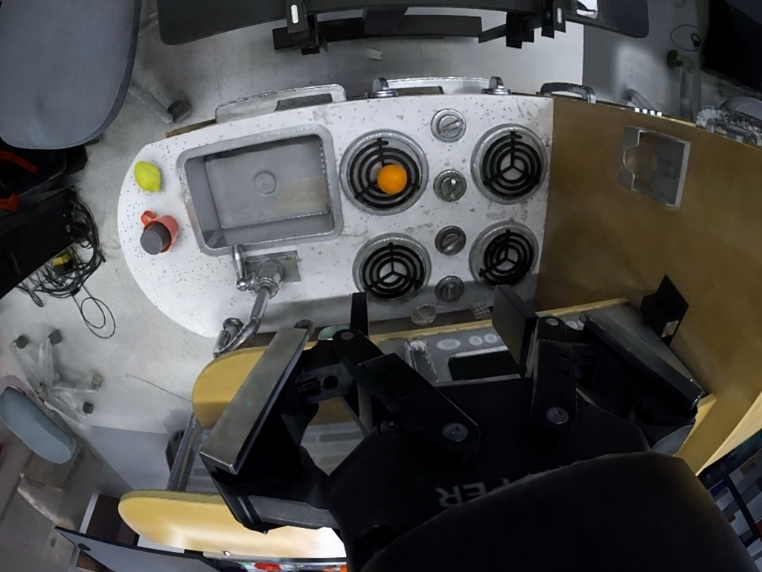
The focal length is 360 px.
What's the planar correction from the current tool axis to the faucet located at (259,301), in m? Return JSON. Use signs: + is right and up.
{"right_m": -0.179, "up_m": -0.137}
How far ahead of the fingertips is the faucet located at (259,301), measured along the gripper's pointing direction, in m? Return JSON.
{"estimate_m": 0.286}
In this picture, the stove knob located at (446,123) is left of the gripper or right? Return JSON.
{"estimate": "right"}
